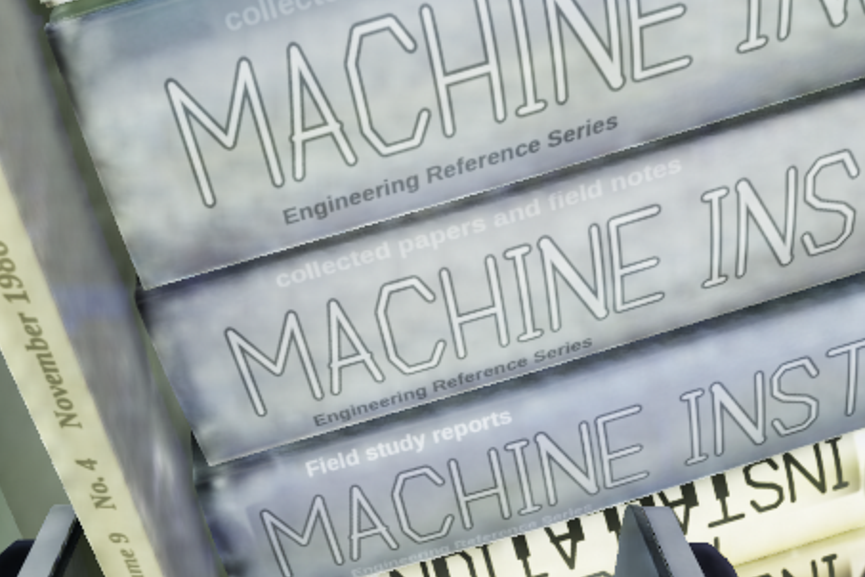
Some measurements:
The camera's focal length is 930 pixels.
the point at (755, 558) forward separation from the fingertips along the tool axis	3.2 centimeters
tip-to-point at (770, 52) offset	Right: 6.2 centimeters; up: 7.6 centimeters; forward: 1.1 centimeters
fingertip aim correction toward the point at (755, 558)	Right: 9.0 centimeters; down: 3.7 centimeters
